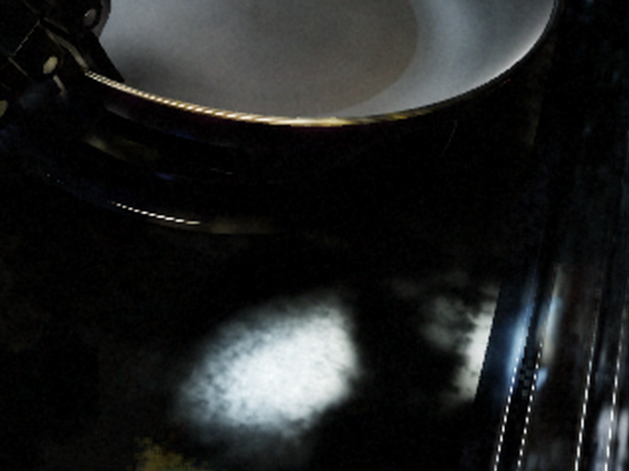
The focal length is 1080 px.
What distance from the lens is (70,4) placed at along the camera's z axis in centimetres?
27.1

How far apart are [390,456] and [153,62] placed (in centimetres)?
15.4

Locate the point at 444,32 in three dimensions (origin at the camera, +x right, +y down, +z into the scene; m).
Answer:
(0.047, -0.074, 0.401)

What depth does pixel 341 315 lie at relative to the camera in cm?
33.3

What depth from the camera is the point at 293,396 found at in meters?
0.31

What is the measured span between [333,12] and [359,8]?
0.01 m

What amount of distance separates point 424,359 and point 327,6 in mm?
146

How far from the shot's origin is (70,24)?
0.908 feet

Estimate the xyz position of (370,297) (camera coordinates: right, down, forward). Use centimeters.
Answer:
(1.7, 1.9, 34.1)

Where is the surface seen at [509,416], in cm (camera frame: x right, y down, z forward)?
(5.5, 5.1, 32.0)

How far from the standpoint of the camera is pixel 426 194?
0.38 m

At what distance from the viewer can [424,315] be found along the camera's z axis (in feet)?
1.12

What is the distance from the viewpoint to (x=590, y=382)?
12.73 inches

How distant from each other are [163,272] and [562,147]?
0.536 feet

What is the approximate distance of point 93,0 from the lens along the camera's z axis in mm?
279

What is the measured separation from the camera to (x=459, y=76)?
1.231 ft

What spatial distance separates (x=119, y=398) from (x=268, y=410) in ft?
0.14
